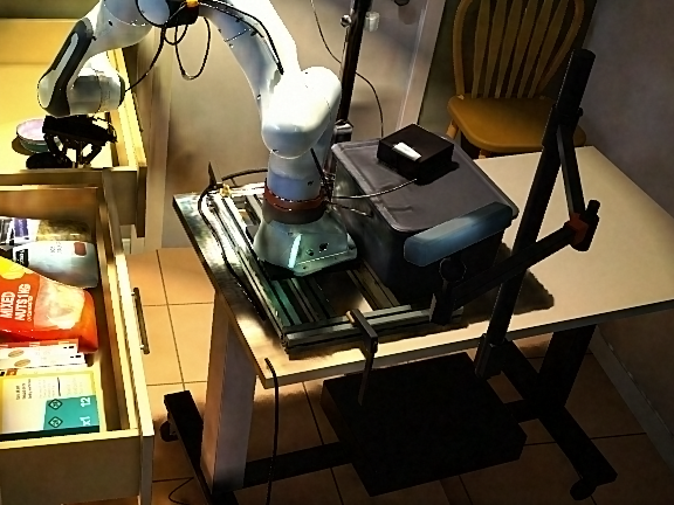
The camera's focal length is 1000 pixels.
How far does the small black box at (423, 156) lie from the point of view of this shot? 7.0 ft
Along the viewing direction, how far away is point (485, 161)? 8.6 ft
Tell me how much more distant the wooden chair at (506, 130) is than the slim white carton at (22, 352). 4.3 ft
